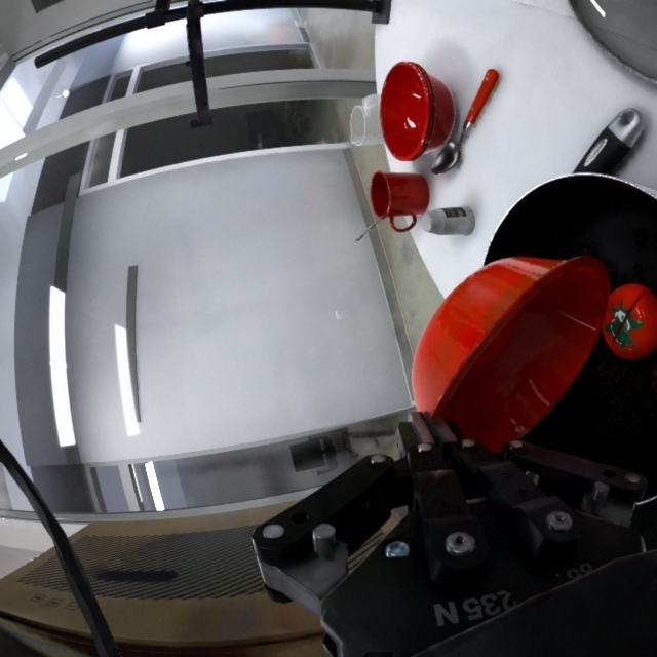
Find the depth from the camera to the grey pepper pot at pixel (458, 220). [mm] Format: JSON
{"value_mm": 415}
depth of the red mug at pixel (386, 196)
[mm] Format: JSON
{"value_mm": 579}
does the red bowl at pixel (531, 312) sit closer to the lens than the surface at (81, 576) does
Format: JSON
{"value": false}
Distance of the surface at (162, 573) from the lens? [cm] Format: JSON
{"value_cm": 25.1}
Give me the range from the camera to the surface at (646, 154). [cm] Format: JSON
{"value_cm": 15.2}
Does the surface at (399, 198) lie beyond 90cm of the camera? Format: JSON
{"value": false}
